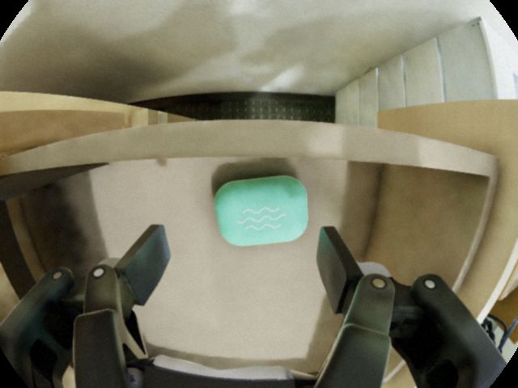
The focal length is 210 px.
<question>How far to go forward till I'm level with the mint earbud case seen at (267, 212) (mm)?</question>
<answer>20 millimetres.</answer>
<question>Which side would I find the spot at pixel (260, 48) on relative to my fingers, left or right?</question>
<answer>That's right.</answer>
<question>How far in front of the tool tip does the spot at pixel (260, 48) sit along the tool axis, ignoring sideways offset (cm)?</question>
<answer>The spot at pixel (260, 48): 21 centimetres.</answer>
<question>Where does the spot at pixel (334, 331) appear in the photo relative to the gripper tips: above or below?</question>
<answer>In the photo, the spot at pixel (334, 331) is below the gripper tips.</answer>
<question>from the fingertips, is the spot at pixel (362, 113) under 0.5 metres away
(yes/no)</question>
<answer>Yes</answer>
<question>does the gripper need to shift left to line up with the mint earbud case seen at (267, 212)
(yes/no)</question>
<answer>No</answer>
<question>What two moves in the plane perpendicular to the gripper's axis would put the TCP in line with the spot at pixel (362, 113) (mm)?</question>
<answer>Move the gripper 202 millimetres to the right and 86 millimetres up.</answer>
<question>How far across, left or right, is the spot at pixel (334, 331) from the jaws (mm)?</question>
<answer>That's 95 millimetres to the right.</answer>
